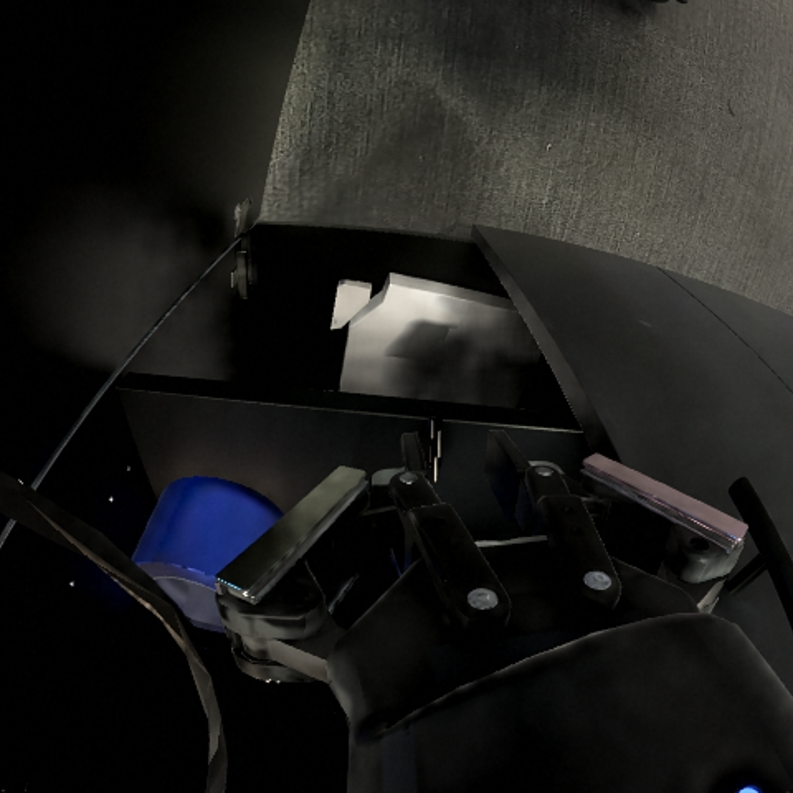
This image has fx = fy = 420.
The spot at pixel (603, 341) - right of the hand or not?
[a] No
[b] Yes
[b] Yes
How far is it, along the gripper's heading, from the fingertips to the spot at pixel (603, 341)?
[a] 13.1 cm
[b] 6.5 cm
[a] 13.1 cm
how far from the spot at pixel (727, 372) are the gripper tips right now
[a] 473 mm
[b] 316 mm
[b] 316 mm
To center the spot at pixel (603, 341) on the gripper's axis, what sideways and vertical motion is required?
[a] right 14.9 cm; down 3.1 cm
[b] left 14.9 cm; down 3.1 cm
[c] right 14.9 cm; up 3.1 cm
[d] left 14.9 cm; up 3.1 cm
[c] right 14.9 cm; up 3.1 cm
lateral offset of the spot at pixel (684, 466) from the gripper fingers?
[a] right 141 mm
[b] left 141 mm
[a] right 141 mm
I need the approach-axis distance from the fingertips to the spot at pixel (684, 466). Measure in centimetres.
0.7 cm.
